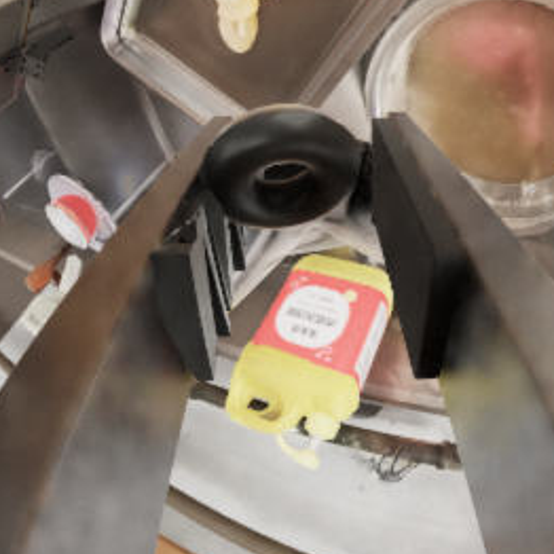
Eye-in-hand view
- Of the two, the yellow jug near (299,364) and the spot at pixel (87,214), which one is farther back?
- The spot at pixel (87,214).
- Under 30 cm from the camera, the spot at pixel (204,552)? Return a boolean.
- False
- Say the depth of the spot at pixel (392,362). I need it in centimetres.
- About 57.8 cm.
- Where along the depth axis is the spot at pixel (542,195), counting from the camera (centimetres)?
- About 54.7 cm.
- Would you say the spot at pixel (225,77) sits under 70 cm away from the camera? Return a boolean.
- True
